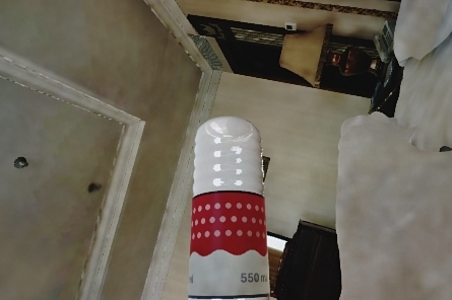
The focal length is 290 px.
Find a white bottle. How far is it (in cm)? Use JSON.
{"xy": [216, 279], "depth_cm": 20.3}
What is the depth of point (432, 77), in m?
1.103
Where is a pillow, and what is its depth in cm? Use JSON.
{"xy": [444, 9], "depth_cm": 88.6}
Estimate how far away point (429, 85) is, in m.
1.123
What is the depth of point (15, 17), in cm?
149.4
